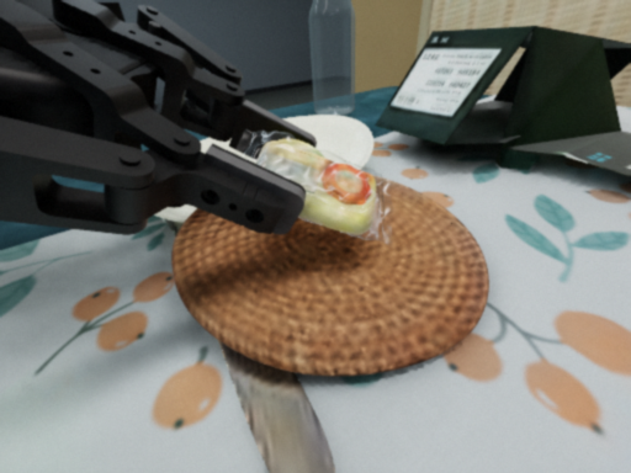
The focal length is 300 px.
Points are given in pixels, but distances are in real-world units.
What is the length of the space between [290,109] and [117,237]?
40.0 centimetres

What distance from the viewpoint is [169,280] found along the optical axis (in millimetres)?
163

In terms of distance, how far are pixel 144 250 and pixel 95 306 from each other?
0.046 m

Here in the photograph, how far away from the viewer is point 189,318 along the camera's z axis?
0.139m

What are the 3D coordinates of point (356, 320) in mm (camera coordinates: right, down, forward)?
(16, 33, 117)

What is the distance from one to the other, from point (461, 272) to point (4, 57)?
0.177 metres

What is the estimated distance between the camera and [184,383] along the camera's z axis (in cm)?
11.2

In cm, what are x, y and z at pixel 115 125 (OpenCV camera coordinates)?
(-6.1, -3.4, 9.1)

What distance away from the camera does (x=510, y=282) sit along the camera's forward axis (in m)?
0.144

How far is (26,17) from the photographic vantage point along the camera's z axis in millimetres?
86

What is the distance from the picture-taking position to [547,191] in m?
0.217

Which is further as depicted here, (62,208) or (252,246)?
(252,246)

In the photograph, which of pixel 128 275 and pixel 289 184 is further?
pixel 128 275

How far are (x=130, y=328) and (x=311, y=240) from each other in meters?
0.092

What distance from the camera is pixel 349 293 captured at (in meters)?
0.127

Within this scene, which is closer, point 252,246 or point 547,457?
point 547,457

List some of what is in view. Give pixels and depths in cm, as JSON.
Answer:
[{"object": "dark green cardboard box", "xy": [549, 105], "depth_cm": 26.0}, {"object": "clear plastic bottle", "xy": [333, 90], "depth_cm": 43.0}]

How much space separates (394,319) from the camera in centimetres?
11.9
